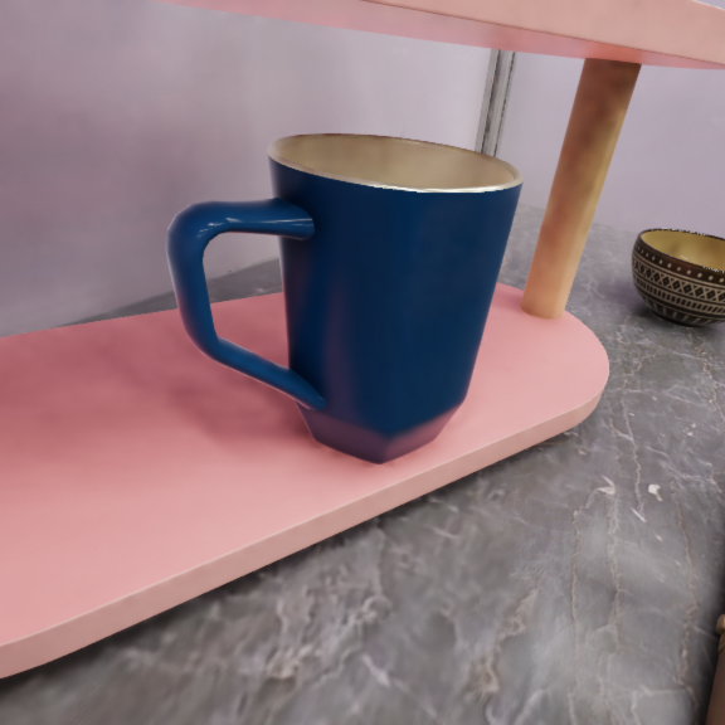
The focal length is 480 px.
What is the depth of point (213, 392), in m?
0.23
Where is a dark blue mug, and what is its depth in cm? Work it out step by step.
Location: (385, 264)
Opposite edges: (166, 239), (485, 323)
Apparent span = sqrt((485 - 166)**2 + (323 - 239)**2) = 330 px
Real span ~ 10.3 cm
Depth = focal length * real span / apparent span = 480 * 10.3 / 330 = 15.0 cm
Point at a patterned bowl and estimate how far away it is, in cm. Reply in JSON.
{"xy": [721, 281], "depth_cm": 36.2}
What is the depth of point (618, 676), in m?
0.17
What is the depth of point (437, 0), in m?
0.11
